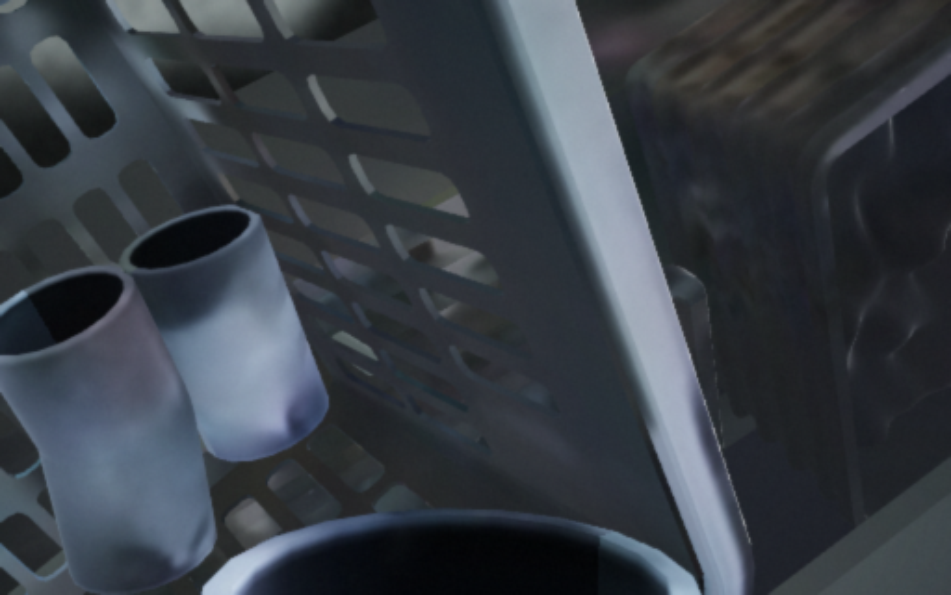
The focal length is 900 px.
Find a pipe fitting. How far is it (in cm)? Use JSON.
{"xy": [134, 504], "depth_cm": 25.2}
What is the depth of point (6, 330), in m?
0.25
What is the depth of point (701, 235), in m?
0.73
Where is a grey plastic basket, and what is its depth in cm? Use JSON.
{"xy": [517, 179], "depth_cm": 15.2}
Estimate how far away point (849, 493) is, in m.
0.73
